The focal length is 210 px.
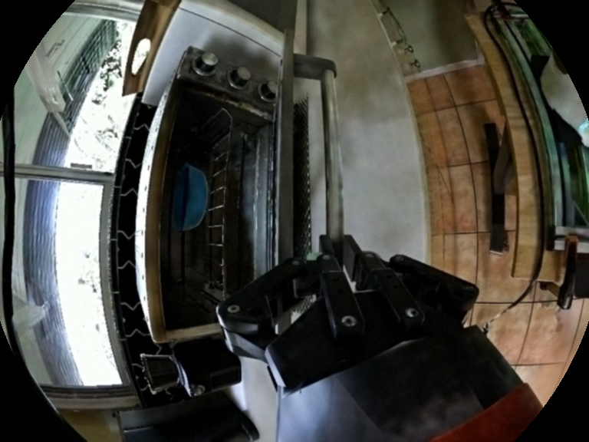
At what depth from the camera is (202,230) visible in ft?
1.702

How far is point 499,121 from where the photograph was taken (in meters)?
0.670

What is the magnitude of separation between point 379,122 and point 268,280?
0.288 m

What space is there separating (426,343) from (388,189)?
266 mm

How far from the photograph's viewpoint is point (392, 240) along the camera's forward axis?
0.863 feet

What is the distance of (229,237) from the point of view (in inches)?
16.98

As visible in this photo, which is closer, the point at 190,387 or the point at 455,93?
the point at 190,387

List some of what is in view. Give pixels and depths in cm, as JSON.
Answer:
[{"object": "coffee grinder", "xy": [209, 358], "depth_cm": 48.1}]

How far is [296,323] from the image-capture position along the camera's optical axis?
7.7cm

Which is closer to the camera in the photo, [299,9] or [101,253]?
[299,9]

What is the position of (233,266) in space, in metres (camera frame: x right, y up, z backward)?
(-0.123, -0.092, -0.414)

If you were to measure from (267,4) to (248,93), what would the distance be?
236 mm

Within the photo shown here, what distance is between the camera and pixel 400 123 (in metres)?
0.256

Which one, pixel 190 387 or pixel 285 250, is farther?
pixel 190 387

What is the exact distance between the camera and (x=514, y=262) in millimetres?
229

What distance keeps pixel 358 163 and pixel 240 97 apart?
212 millimetres

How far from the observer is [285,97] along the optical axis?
0.153 metres

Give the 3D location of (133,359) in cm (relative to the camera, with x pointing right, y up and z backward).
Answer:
(-50.7, -43.7, -44.0)
